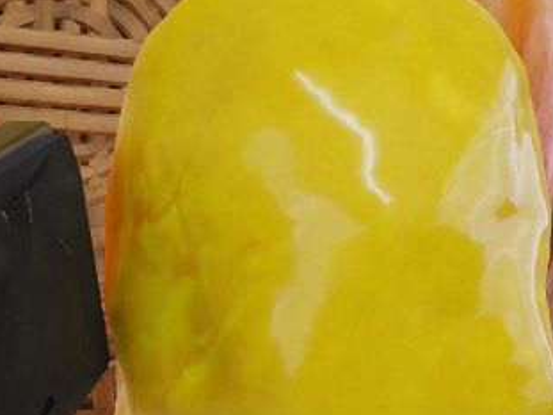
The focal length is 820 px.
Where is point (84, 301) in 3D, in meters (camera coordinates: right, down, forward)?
(-0.017, 0.009, 0.080)

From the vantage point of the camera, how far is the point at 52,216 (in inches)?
2.91

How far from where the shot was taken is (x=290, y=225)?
7.2 centimetres

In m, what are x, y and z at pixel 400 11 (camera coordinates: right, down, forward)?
(0.012, -0.018, 0.077)

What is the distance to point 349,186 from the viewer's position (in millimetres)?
71

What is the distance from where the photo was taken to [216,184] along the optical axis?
7.5 centimetres

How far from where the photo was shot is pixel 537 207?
8.3 centimetres

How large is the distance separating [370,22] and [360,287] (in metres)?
0.024

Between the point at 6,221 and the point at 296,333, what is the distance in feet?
0.080

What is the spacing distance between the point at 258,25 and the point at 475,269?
30mm

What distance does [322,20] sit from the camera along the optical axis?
3.02 inches

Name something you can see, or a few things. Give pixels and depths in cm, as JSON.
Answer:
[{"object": "yellow fruit", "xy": [338, 301], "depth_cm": 7.2}]

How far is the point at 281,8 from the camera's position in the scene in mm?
78

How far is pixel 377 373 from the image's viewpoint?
0.072 m
